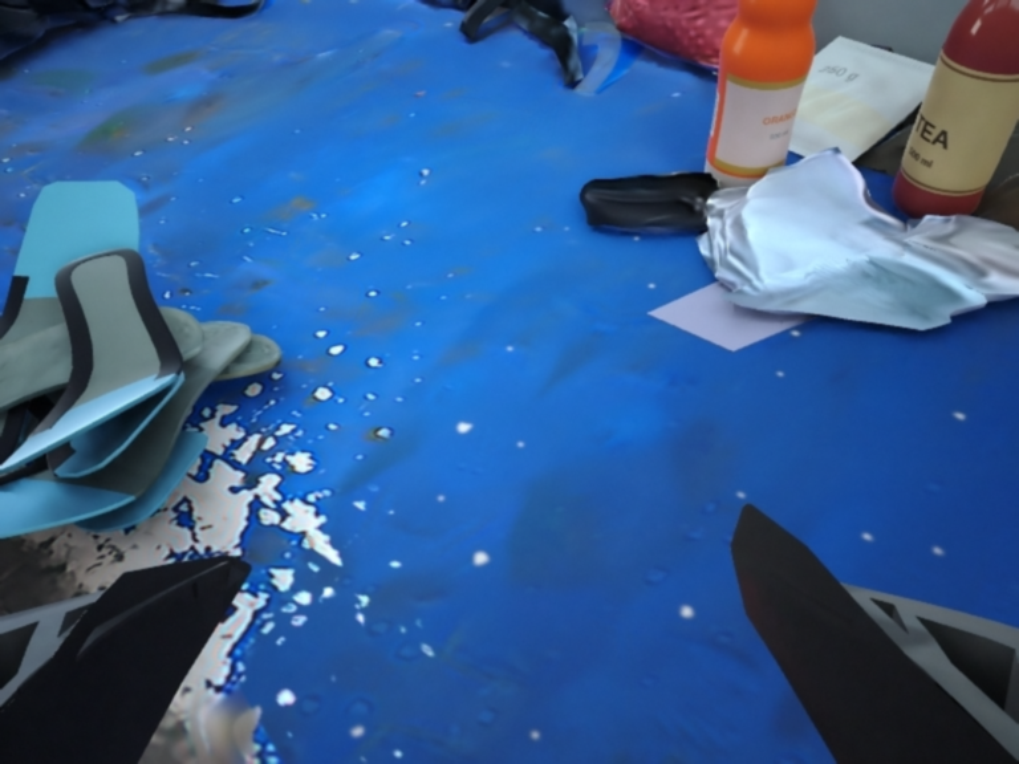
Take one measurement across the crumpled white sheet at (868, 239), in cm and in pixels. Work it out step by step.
Real size: about 22.7 cm
Endpoints: (703, 258), (1004, 224)
Size in pixels = sqrt((1004 - 703)^2 + (258 - 224)^2) = 303 px
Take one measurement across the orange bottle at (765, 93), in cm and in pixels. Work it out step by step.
Real size: about 6.3 cm
Endpoints: (716, 87), (799, 98)
Size in pixels = sqrt((799 - 716)^2 + (98 - 87)^2) = 84 px
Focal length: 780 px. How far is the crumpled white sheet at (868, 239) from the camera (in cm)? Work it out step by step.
Distance = focal length * real size / size in pixels = 780 * 22.7 / 303 = 58.4 cm
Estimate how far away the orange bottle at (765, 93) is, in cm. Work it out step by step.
Distance = focal length * real size / size in pixels = 780 * 6.3 / 84 = 58.5 cm
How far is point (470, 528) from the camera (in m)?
0.459
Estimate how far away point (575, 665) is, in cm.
40.0
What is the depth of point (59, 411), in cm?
42.6
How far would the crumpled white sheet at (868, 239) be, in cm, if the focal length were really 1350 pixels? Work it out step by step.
Distance = focal length * real size / size in pixels = 1350 * 22.7 / 303 = 101.1 cm
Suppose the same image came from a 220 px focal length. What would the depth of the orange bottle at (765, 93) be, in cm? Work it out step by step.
Distance = focal length * real size / size in pixels = 220 * 6.3 / 84 = 16.5 cm
